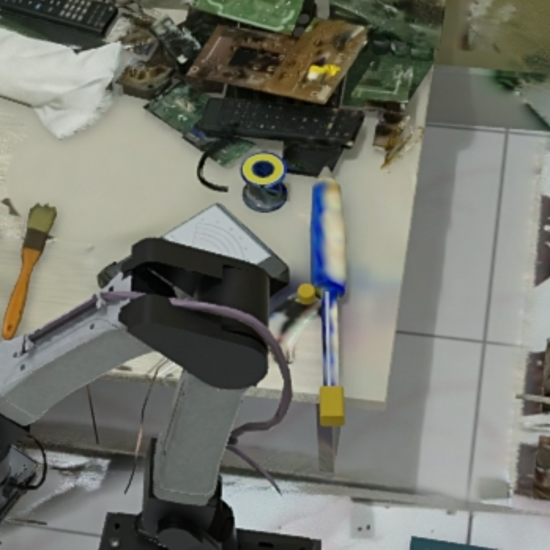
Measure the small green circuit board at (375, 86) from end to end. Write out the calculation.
Actual size ≈ 5.7 cm
Edges: (357, 84), (409, 91)
Apparent size = √((409 − 357)² + (91 − 84)²) = 52 px
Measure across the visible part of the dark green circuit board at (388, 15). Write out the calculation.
Actual size ≈ 12.8 cm
Edges: (329, 6), (442, 24)
Apparent size = √((442 − 329)² + (24 − 6)²) = 114 px
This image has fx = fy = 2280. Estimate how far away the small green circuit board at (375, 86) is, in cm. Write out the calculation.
Distance from the camera = focal length × actual size / apparent size = 2280 × 5.7 / 52 = 249.9 cm
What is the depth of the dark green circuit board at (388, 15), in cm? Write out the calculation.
Distance from the camera = focal length × actual size / apparent size = 2280 × 12.8 / 114 = 256.0 cm
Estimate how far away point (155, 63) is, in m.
2.661
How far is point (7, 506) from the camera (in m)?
2.145
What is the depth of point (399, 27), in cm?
258.3
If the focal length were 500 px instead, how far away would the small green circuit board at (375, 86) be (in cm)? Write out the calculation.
Distance from the camera = focal length × actual size / apparent size = 500 × 5.7 / 52 = 54.8 cm
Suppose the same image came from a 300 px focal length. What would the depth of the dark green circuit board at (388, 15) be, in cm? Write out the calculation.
Distance from the camera = focal length × actual size / apparent size = 300 × 12.8 / 114 = 33.7 cm
